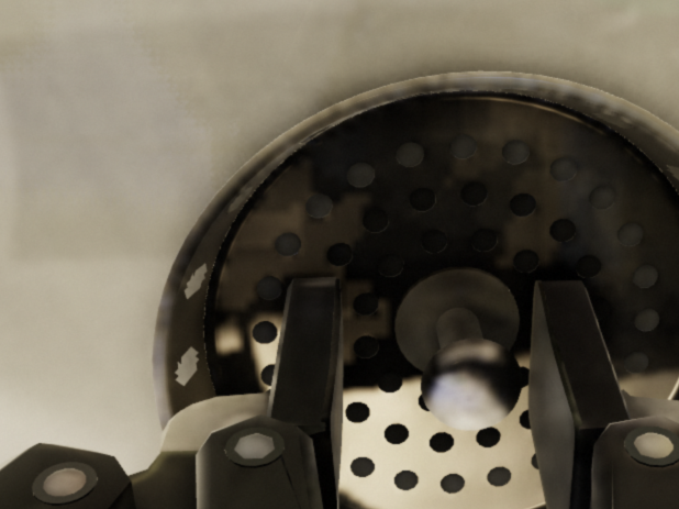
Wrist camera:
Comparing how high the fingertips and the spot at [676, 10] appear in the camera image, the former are lower.
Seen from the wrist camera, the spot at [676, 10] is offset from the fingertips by 32 millimeters to the right.
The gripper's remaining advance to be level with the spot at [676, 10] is 14 millimeters.
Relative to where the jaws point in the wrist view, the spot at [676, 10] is 42 millimeters up.
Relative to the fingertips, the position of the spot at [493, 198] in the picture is higher.
